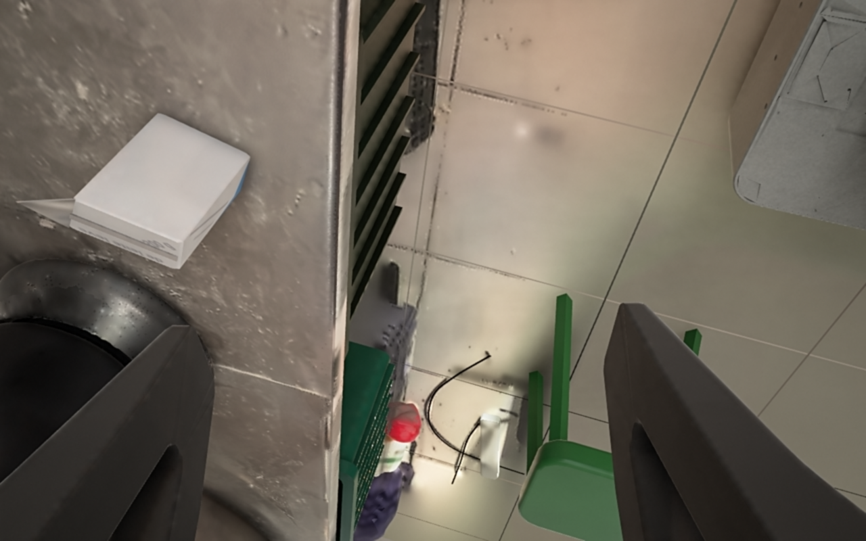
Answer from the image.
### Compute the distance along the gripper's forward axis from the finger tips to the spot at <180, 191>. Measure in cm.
24.9 centimeters

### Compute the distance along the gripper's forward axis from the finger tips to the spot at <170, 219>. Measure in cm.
22.6 centimeters

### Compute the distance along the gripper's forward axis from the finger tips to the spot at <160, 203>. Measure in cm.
23.5 centimeters

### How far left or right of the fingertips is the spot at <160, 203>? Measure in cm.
left by 14.5 centimeters

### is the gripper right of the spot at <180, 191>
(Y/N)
Y

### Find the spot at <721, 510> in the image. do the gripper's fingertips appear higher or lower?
higher

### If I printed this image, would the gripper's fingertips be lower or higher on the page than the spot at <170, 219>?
lower

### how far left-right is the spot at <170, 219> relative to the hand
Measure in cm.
left by 13.8 centimeters

